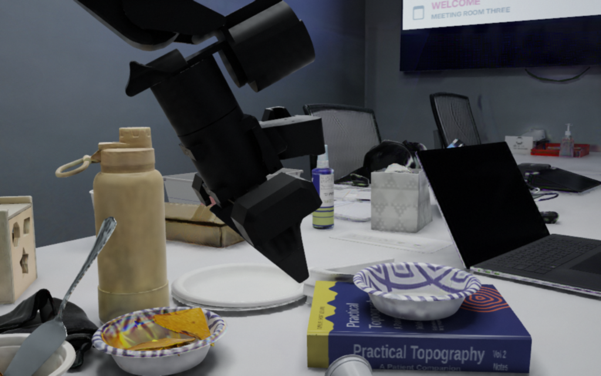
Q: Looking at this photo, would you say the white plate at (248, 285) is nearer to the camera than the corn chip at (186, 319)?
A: No
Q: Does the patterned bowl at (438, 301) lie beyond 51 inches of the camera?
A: No
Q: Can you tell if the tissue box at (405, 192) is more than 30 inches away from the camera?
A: Yes
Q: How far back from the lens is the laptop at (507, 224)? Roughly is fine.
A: 47 inches
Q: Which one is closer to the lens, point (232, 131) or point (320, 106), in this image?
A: Point (232, 131)
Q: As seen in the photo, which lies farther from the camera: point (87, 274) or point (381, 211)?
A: Point (381, 211)
